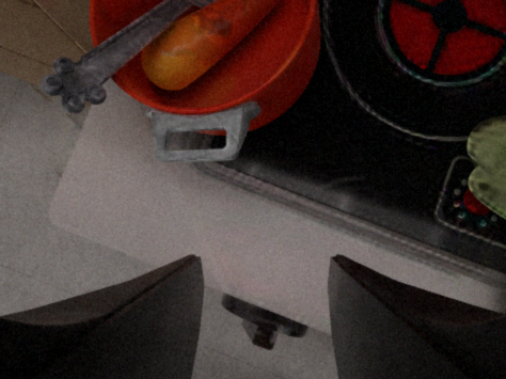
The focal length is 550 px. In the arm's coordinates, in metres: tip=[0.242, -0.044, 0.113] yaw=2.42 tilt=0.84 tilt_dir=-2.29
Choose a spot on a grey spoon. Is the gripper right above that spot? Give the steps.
Grey spoon: pixel (103, 58)
Going straight down, the gripper lands at: (271, 259)
Offset right in the image ≈ -0.059 m
Offset up in the image ≈ 0.072 m
Image right, in the arm's axes = (cos(yaw), sin(yaw)) = (cos(2.42), sin(2.42)) = (-0.751, 0.661)
Image up, in the arm's axes = (-sin(yaw), cos(yaw)) = (-0.661, -0.751)
Move = offset right · image right + offset up · image up = -0.059 · (-0.751, 0.661) + 0.072 · (-0.661, -0.751) = (-0.003, -0.093) m
New position = tip + move = (0.242, -0.044) + (-0.003, -0.093) = (0.239, -0.137) m
Length of the move = √((-0.003)² + (-0.093)²) = 0.093 m
Lined up (within 0.02 m)? 0.093 ≥ 0.02, so no
